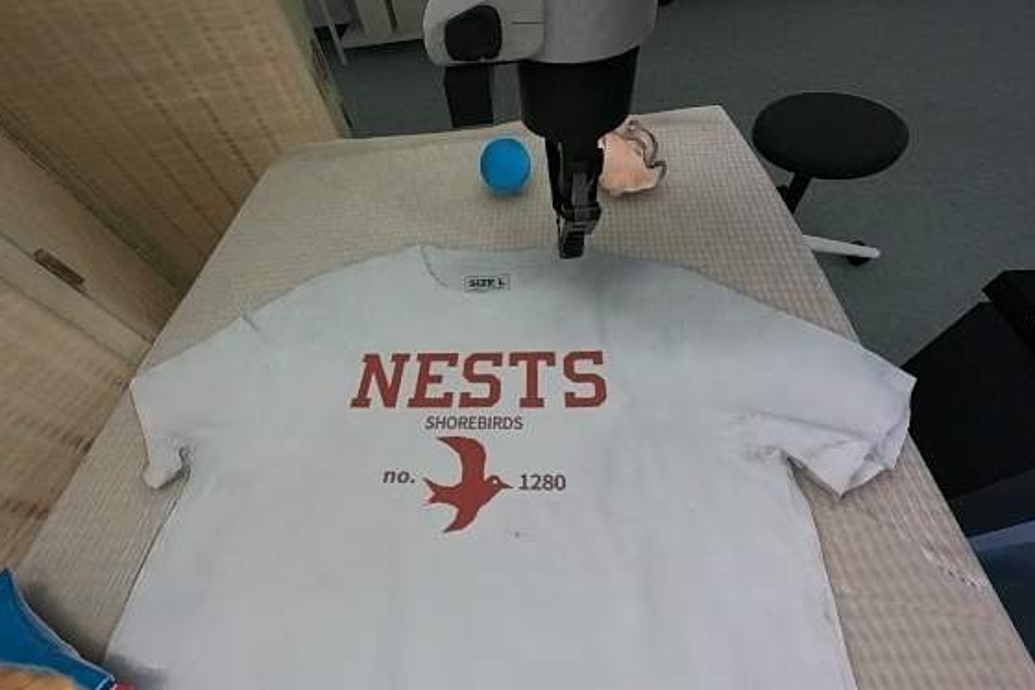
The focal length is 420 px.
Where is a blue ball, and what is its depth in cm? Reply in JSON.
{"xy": [511, 172], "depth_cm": 51.1}
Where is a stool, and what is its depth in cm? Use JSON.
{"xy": [790, 126], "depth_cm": 105.3}
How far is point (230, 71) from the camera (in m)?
0.633
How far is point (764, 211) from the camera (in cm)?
48.6
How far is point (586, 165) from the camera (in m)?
0.281
